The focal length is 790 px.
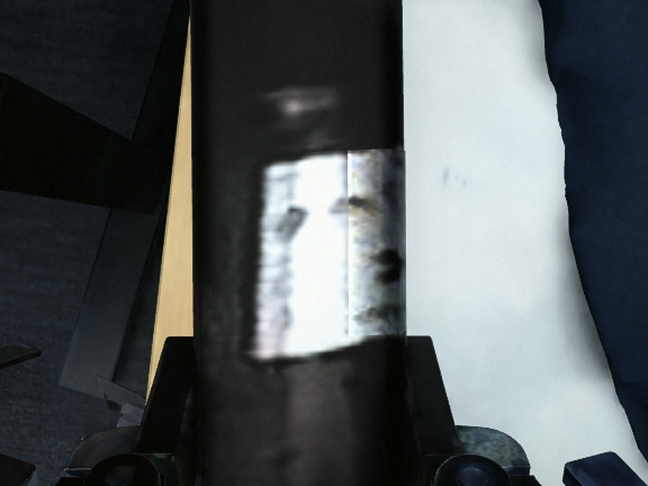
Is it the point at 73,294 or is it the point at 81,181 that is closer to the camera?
the point at 81,181

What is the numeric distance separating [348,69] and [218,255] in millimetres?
45

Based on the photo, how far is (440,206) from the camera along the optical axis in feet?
0.719

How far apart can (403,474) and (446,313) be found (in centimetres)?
7.1

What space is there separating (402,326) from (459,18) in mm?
101

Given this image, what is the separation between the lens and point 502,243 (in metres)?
0.221

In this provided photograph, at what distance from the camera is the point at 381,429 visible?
15.7cm

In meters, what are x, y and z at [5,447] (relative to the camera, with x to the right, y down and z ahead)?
(-0.453, 0.290, 1.112)

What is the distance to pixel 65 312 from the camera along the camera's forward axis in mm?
1113

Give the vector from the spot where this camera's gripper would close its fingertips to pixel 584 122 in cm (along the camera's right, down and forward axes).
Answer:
(7.6, -6.0, 4.4)

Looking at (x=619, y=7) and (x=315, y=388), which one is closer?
(x=315, y=388)

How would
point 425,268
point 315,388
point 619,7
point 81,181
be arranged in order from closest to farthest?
point 315,388 < point 619,7 < point 425,268 < point 81,181

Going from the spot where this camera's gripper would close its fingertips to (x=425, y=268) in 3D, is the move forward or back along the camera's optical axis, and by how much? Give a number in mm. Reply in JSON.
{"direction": "forward", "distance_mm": 47}

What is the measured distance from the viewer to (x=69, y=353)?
42.30 inches

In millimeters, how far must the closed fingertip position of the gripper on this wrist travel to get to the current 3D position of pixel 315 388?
17

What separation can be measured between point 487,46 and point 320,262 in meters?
0.097

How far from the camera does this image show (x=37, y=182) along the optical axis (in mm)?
628

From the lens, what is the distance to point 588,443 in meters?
0.221

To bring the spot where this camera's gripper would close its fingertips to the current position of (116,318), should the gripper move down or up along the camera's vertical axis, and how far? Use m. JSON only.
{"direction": "down", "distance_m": 0.076}

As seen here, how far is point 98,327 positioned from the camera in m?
1.074

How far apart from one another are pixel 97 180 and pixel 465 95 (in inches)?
24.37

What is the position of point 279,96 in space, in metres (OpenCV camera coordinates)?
(-0.009, -0.029, 0.157)

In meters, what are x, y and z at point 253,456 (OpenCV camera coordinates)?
(-0.014, 0.042, 0.156)

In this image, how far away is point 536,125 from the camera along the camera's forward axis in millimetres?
221

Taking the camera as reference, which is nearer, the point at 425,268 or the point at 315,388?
the point at 315,388

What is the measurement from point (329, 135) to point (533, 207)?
0.087m

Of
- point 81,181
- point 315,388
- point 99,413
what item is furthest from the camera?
point 99,413
